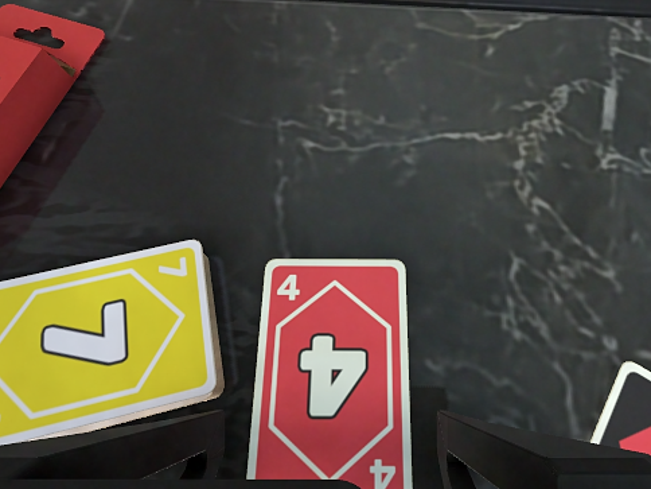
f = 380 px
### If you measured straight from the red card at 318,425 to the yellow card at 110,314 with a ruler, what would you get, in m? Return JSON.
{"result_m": 0.084}

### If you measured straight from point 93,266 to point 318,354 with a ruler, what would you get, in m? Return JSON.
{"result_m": 0.090}

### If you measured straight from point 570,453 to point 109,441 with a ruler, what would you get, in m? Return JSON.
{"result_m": 0.083}

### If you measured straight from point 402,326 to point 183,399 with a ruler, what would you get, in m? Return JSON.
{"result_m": 0.080}

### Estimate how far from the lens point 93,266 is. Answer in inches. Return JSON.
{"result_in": 6.0}

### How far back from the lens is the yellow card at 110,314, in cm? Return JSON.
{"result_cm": 14.7}

